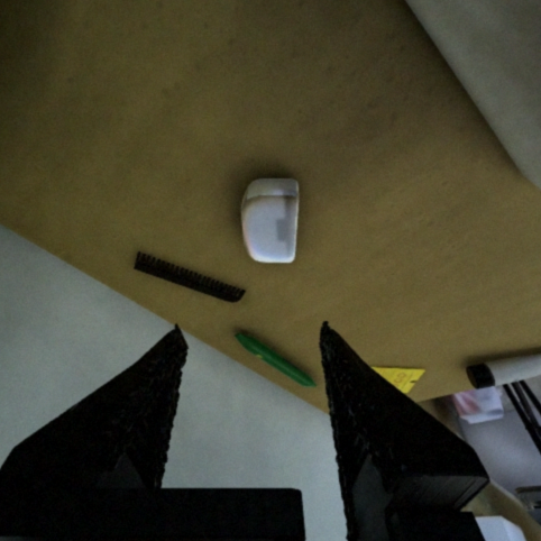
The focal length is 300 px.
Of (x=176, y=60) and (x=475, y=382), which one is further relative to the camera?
(x=475, y=382)

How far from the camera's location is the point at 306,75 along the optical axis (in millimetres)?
163

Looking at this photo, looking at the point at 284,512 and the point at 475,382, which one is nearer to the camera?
the point at 284,512

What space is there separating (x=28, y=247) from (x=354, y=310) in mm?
297

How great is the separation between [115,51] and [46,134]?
74mm

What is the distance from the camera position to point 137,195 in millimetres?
217

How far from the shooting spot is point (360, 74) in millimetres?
162

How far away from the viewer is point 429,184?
0.670ft

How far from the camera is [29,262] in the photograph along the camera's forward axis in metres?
0.242

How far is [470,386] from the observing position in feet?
1.308

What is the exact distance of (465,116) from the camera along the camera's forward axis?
0.574ft

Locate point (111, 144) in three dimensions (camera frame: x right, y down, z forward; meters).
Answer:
(-0.102, -0.081, 0.191)

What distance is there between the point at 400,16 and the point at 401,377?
36.2cm

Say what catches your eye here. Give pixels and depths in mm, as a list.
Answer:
- black comb (155, 269): 263 mm
- green stick (250, 341): 324 mm
- white rounded case (260, 207): 191 mm

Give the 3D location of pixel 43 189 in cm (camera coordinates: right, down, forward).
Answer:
(-16.6, -5.9, 21.5)

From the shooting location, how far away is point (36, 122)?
0.184 meters

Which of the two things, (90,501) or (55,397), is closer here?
(90,501)

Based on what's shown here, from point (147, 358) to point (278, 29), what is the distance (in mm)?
165
